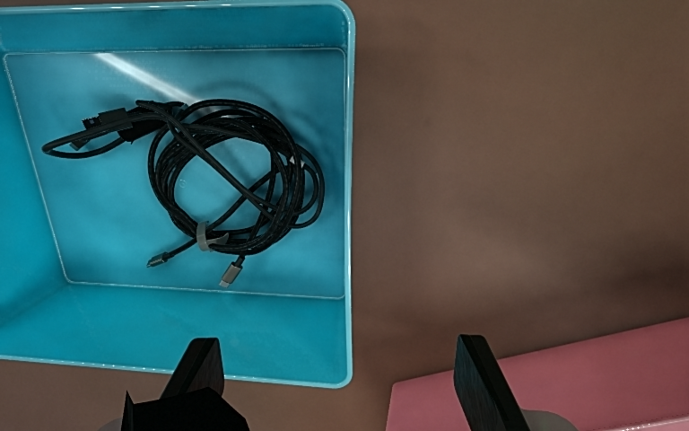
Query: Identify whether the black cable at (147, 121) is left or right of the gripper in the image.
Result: left
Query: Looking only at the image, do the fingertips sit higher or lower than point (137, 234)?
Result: lower
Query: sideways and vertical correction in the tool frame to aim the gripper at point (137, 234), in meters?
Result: 0.196 meters left, then 0.040 meters down
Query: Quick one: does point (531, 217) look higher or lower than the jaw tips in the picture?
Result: higher
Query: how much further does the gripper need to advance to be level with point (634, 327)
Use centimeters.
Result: 16.6 centimeters
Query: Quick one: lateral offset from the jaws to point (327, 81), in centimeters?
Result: 1.1 centimeters left
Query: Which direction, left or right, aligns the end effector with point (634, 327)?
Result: right
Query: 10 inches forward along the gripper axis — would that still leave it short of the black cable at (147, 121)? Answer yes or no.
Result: no
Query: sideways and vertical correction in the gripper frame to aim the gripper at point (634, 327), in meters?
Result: 0.262 meters right, then 0.111 meters down
